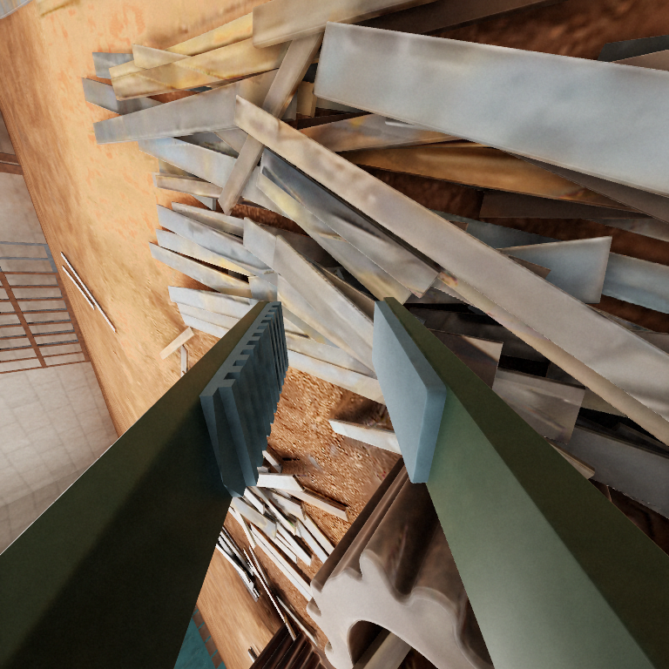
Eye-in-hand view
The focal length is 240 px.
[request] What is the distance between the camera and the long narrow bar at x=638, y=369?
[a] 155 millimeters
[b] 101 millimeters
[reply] [b] 101 millimeters
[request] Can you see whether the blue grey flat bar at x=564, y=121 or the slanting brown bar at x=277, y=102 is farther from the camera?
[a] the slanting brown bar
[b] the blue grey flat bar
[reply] [a] the slanting brown bar
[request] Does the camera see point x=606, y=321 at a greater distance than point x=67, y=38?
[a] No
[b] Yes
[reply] [a] No
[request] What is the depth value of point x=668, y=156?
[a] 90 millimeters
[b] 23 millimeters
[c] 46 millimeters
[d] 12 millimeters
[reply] [a] 90 millimeters
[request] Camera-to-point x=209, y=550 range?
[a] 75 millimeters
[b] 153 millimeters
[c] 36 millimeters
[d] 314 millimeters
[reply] [c] 36 millimeters
